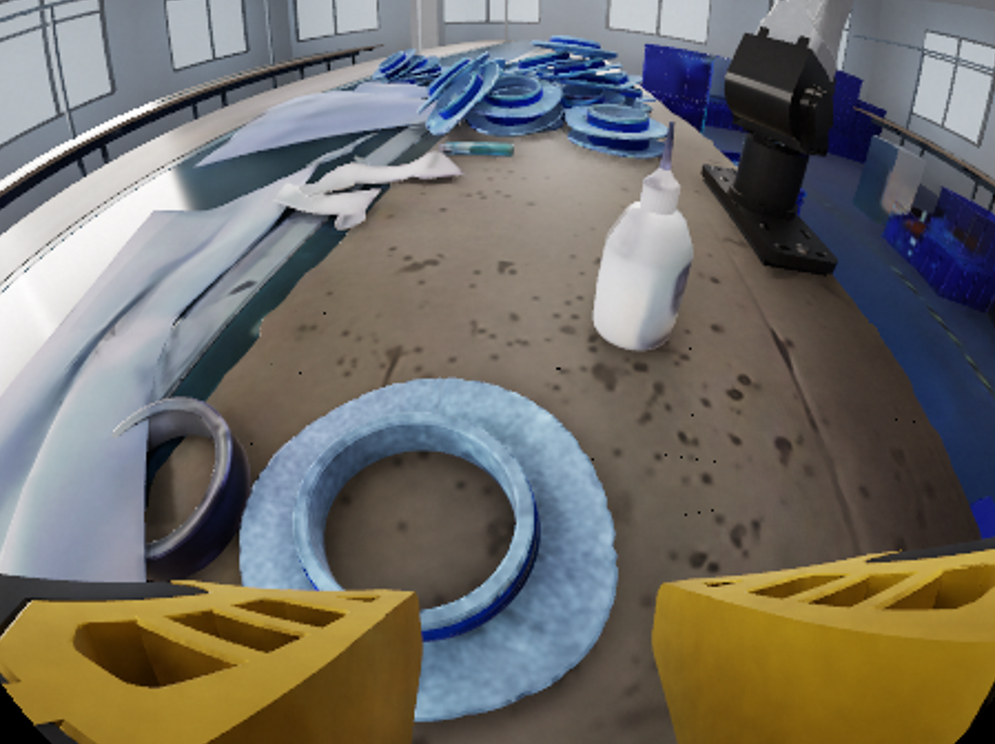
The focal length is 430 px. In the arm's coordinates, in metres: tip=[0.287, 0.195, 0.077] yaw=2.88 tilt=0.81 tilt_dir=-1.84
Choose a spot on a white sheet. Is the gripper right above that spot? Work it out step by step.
White sheet: at (63, 517)
Going straight down, the gripper lands at: (522, 655)
Offset right in the picture ≈ -0.179 m
Offset up in the picture ≈ 0.006 m
Picture right, in the arm's axes = (cos(yaw), sin(yaw)) = (cos(2.88), sin(2.88)) = (-0.966, 0.259)
Picture up, in the arm's axes = (-sin(yaw), cos(yaw)) = (-0.259, -0.966)
Move = offset right × picture right + offset up × picture up = -0.179 × (-0.966, 0.259) + 0.006 × (-0.259, -0.966) = (0.171, -0.052) m
New position = tip + move = (0.287, 0.195) + (0.171, -0.052) = (0.458, 0.143) m
Length of the move = √(0.171² + (-0.052)²) = 0.179 m
Lined up (within 0.02 m)? 0.179 ≥ 0.02, so no
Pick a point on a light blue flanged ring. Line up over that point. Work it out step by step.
Light blue flanged ring: at (550, 614)
Going straight down, the gripper lands at: (522, 655)
Offset right in the picture ≈ 0.009 m
Offset up in the picture ≈ 0.014 m
Picture right, in the arm's axes = (cos(yaw), sin(yaw)) = (cos(2.88), sin(2.88)) = (-0.966, 0.259)
Picture up, in the arm's axes = (-sin(yaw), cos(yaw)) = (-0.259, -0.966)
Move = offset right × picture right + offset up × picture up = 0.009 × (-0.966, 0.259) + 0.014 × (-0.259, -0.966) = (-0.012, -0.011) m
New position = tip + move = (0.287, 0.195) + (-0.012, -0.011) = (0.275, 0.184) m
Length of the move = √((-0.012)² + (-0.011)²) = 0.016 m
Already lined up (within 0.02 m)? 0.016 < 0.02, so yes
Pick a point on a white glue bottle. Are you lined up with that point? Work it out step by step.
White glue bottle: at (643, 266)
Going straight down, the gripper lands at: (522, 655)
Offset right in the picture ≈ 0.054 m
Offset up in the picture ≈ 0.136 m
Picture right, in the arm's axes = (cos(yaw), sin(yaw)) = (cos(2.88), sin(2.88)) = (-0.966, 0.259)
Picture up, in the arm's axes = (-sin(yaw), cos(yaw)) = (-0.259, -0.966)
Move = offset right × picture right + offset up × picture up = 0.054 × (-0.966, 0.259) + 0.136 × (-0.259, -0.966) = (-0.087, -0.117) m
New position = tip + move = (0.287, 0.195) + (-0.087, -0.117) = (0.200, 0.078) m
Length of the move = √((-0.087)² + (-0.117)²) = 0.146 m
Lined up (within 0.02 m)? 0.146 ≥ 0.02, so no
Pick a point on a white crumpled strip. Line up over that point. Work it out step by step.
White crumpled strip: at (315, 202)
Going straight down, the gripper lands at: (522, 655)
Offset right in the picture ≈ -0.167 m
Offset up in the picture ≈ 0.308 m
Picture right, in the arm's axes = (cos(yaw), sin(yaw)) = (cos(2.88), sin(2.88)) = (-0.966, 0.259)
Picture up, in the arm's axes = (-sin(yaw), cos(yaw)) = (-0.259, -0.966)
Move = offset right × picture right + offset up × picture up = -0.167 × (-0.966, 0.259) + 0.308 × (-0.259, -0.966) = (0.082, -0.341) m
New position = tip + move = (0.287, 0.195) + (0.082, -0.341) = (0.369, -0.146) m
Length of the move = √(0.082² + (-0.341)²) = 0.351 m
Already lined up (within 0.02 m)? 0.351 ≥ 0.02, so no
